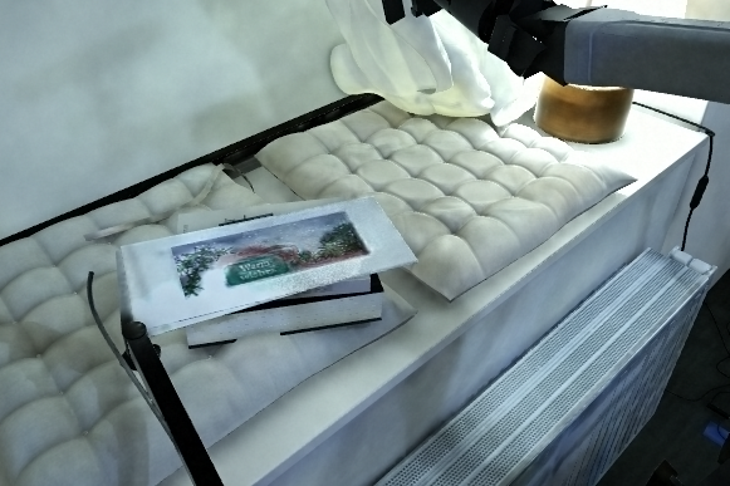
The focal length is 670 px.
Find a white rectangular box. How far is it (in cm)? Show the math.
Pixel: (180, 290)
Edge pixels: (119, 295), (398, 231)
Apparent span = √((398 - 119)² + (295 - 231)²) = 286 px
Actual span ≈ 31.0 cm
Distance from the camera = focal length · actual span / apparent span = 670 · 31.0 / 286 = 72.6 cm
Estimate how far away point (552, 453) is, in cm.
96.3
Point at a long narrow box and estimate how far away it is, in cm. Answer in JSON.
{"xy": [201, 220], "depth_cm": 78.4}
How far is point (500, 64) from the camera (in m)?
1.087
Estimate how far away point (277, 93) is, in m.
1.092
